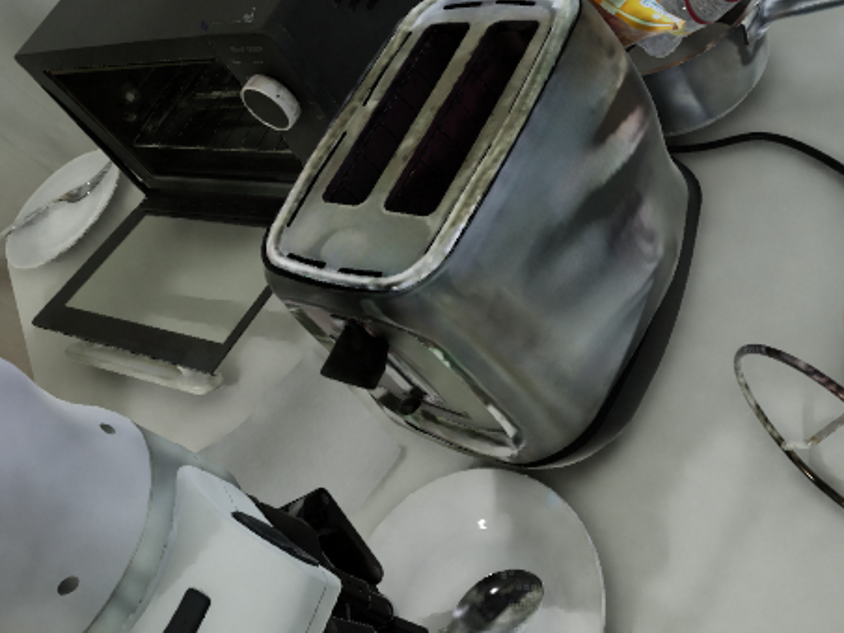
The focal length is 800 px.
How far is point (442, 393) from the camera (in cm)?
46.4
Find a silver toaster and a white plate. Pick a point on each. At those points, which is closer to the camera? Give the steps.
Silver toaster: pixel (539, 287), depth ≈ 41.2 cm
White plate: pixel (32, 237), depth ≈ 95.2 cm
Compare the depths: 41.2 < 95.2
Closer: silver toaster
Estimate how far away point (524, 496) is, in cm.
48.0
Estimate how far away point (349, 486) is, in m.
0.558
